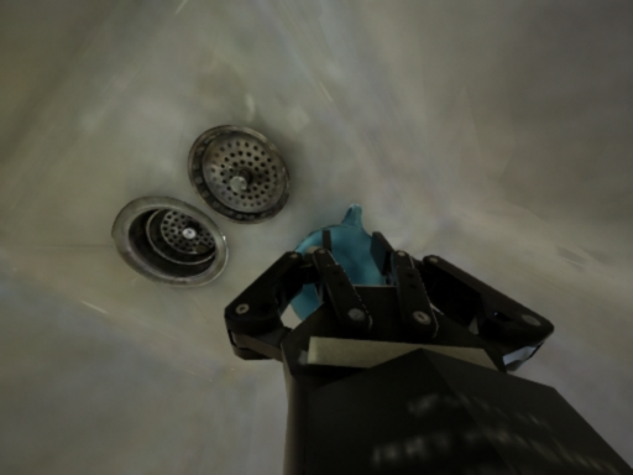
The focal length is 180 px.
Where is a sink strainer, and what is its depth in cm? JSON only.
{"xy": [246, 171], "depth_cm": 16.7}
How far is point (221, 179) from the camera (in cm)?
17.0
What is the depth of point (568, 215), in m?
0.098
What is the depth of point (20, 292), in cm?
18.7
